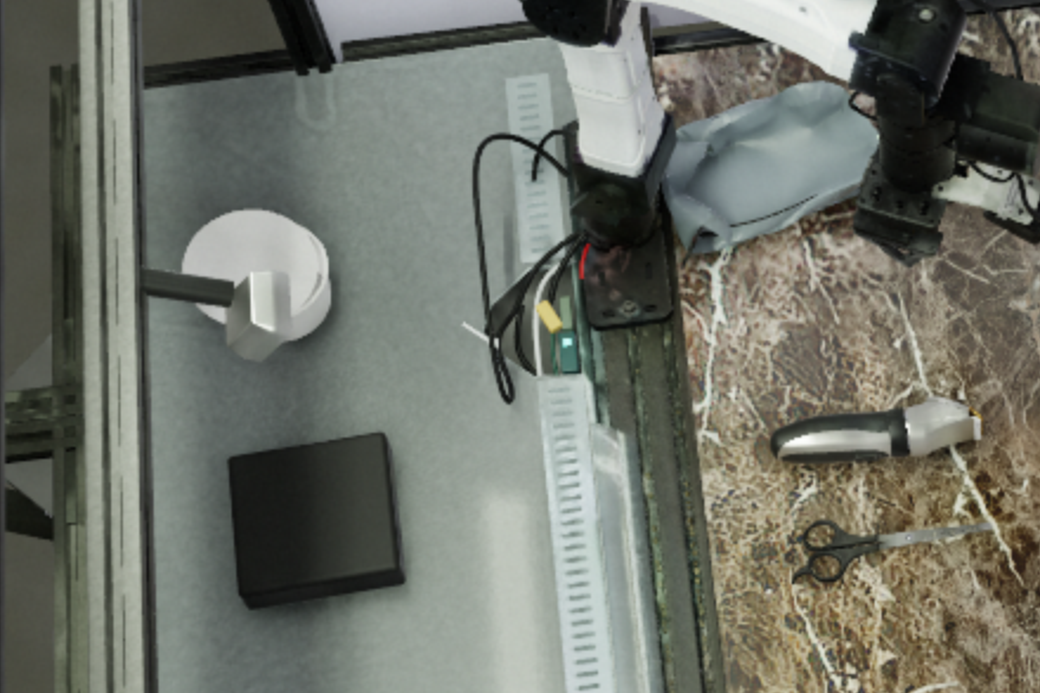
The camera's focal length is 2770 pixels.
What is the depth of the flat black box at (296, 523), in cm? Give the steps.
Real size ~ 13.3 cm
Endpoints: (234, 533), (399, 507)
Apparent size = sqrt((399 - 234)**2 + (533 - 507)**2) = 167 px
Distance from the camera = focal length * real size / apparent size = 2770 * 13.3 / 167 = 220.6 cm
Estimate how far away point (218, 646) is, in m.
2.213
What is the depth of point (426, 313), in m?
2.329
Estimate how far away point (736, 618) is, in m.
2.207
